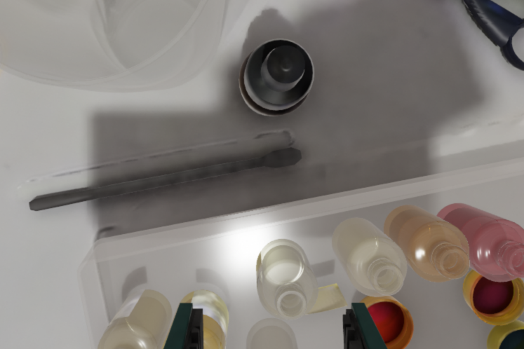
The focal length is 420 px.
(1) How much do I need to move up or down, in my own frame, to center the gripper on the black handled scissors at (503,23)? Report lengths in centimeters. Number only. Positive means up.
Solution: +9.9
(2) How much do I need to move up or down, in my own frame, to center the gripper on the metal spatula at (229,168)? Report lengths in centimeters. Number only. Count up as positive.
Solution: +3.1
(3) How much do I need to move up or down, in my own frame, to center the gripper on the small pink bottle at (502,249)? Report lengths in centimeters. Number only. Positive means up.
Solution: +1.3
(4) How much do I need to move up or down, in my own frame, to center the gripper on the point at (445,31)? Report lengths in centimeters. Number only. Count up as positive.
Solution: +9.6
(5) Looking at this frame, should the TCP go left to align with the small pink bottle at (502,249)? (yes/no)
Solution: No.
